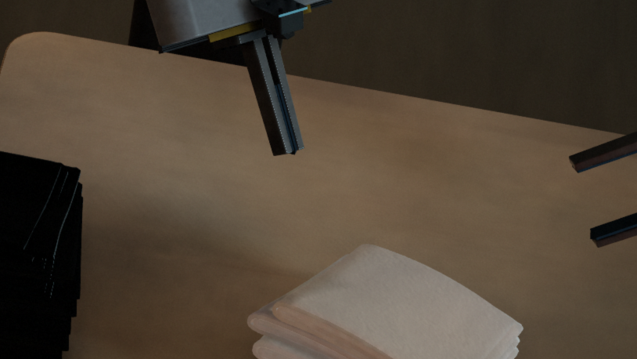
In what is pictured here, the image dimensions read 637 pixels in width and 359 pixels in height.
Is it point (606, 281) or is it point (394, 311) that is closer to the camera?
point (394, 311)

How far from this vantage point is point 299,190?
2.72 m

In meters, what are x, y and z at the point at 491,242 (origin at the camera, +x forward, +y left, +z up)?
(2.707, -0.144, -0.052)

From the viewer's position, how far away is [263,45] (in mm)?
2493

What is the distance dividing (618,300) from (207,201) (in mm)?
349

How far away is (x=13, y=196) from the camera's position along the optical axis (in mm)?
2490

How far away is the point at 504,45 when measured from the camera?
4291 mm

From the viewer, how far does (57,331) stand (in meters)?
2.47

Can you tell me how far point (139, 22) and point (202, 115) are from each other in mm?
228

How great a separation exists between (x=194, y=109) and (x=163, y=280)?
23.9 centimetres

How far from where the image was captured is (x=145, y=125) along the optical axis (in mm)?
2763

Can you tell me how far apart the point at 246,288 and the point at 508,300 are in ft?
0.71

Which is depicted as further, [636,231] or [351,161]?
[351,161]

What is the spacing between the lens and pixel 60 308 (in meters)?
2.46

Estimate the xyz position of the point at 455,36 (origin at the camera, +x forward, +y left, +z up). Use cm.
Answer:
(428.9, -18.0, 18.8)

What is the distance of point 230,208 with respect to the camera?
268.9 centimetres

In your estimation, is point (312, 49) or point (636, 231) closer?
point (636, 231)
